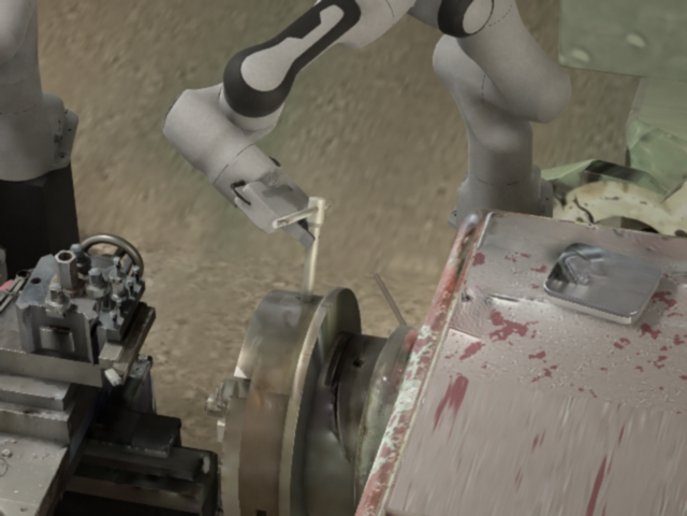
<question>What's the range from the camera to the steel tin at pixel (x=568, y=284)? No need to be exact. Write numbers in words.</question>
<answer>three hundred eighty-nine centimetres</answer>
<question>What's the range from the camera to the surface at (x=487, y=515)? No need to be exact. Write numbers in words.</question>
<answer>three hundred fifty-seven centimetres</answer>
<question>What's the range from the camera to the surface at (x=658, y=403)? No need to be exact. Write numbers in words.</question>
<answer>three hundred seventy-three centimetres</answer>
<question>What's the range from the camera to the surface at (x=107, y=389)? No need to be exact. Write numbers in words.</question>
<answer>four hundred forty-six centimetres</answer>
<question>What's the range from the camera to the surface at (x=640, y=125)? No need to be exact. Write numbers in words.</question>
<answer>five hundred fifty-one centimetres</answer>
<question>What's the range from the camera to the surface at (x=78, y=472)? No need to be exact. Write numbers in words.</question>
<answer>four hundred thirty-nine centimetres</answer>
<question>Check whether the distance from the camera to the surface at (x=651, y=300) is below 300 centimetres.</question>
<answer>no</answer>
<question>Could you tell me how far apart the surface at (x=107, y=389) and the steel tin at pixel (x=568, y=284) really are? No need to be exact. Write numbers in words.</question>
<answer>ninety-three centimetres</answer>
